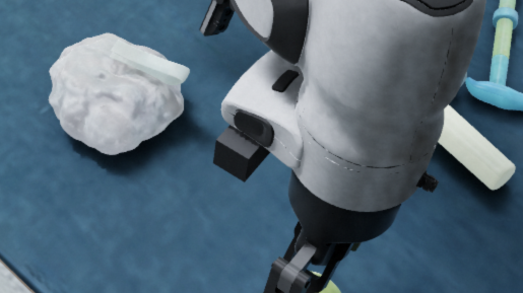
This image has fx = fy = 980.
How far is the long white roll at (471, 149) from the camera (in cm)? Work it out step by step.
True span ≈ 3.2 cm
Endpoints: (460, 162), (483, 136)
Apparent span = sqrt((483 - 460)^2 + (162 - 136)^2) = 35 px
Distance = focal length * true span / apparent span = 980 * 3.2 / 35 = 89.6 cm
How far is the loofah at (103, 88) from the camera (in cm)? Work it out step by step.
True span ≈ 12.0 cm
Endpoints: (53, 64), (170, 122)
Apparent span = sqrt((170 - 53)^2 + (122 - 64)^2) = 131 px
Distance = focal length * true span / apparent span = 980 * 12.0 / 131 = 89.8 cm
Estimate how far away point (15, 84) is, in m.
0.965
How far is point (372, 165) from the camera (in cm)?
56.0
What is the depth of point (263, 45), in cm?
102.6
